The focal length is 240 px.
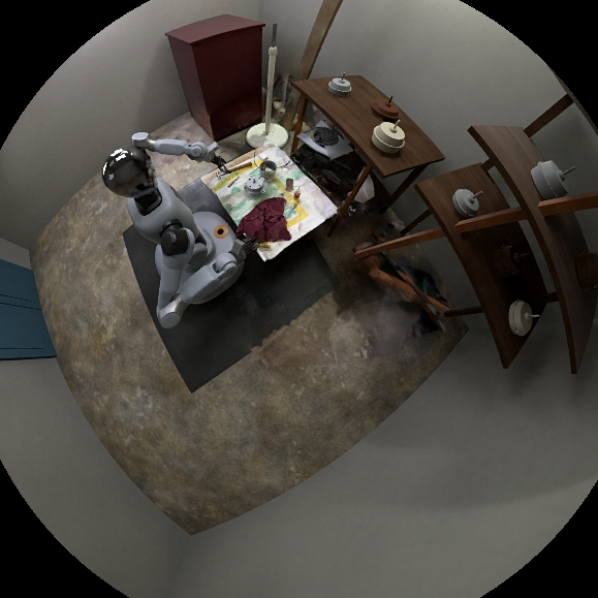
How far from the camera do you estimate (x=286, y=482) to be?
144.2cm

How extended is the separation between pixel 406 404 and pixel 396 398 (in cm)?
10.2

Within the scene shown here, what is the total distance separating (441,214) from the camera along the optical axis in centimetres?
74.4

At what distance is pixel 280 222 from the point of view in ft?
4.229

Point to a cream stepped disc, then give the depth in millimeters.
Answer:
(384, 135), 842 millimeters

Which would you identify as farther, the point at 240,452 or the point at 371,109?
the point at 240,452

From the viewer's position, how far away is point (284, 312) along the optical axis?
161.6cm

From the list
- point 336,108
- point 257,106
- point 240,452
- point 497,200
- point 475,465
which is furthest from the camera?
point 257,106

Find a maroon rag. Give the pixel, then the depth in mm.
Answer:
[270, 222], 1287 mm

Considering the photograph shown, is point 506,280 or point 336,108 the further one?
point 336,108

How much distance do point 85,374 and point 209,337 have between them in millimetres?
1281

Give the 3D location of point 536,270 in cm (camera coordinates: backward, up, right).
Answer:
(-79.5, 16.8, 127.3)

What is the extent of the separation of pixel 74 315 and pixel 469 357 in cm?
331.6

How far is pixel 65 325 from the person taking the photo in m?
1.372

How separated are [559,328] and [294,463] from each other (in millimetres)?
2092

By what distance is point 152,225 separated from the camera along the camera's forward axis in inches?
28.89

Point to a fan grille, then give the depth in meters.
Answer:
(321, 138), 1.367 meters

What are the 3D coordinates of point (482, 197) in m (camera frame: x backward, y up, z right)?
(-0.800, 0.486, 0.862)

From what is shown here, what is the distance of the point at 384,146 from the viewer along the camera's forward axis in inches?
34.97

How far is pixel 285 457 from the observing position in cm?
147.6
